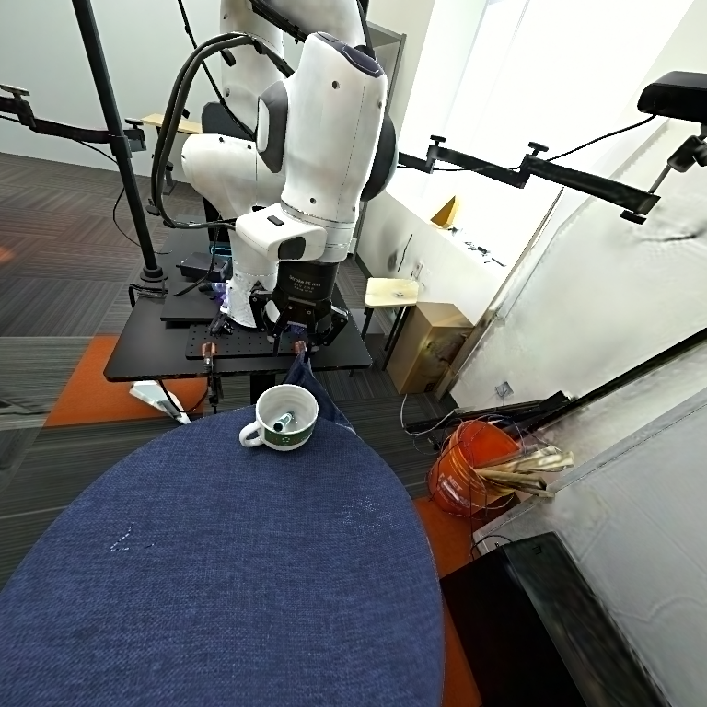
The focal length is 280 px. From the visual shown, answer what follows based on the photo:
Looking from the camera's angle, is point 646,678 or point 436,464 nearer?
point 646,678

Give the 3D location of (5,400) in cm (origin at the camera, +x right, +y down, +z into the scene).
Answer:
(-154.1, 21.0, 123.8)

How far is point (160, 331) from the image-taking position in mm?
688

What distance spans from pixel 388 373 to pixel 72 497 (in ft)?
5.28

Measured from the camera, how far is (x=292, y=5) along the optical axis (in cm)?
34.6

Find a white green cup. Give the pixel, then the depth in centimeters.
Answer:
[291,440], 52.2 centimeters

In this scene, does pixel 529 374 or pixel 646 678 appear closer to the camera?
pixel 646 678

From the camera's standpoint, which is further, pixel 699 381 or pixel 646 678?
pixel 699 381

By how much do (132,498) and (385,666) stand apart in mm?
451

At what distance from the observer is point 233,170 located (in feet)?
1.67

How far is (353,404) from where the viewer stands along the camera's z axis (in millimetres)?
1655

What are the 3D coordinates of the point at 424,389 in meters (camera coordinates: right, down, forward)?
(0.469, 0.239, 1.838)

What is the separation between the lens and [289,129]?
0.26 m

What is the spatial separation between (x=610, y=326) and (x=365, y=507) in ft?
3.47

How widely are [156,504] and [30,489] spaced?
1064 millimetres

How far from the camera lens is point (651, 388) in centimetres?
88.3

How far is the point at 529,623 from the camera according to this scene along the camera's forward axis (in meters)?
0.72

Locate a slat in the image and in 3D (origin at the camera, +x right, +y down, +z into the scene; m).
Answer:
(504, 479), at (0.521, 0.435, 0.969)

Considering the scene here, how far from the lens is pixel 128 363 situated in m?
0.60
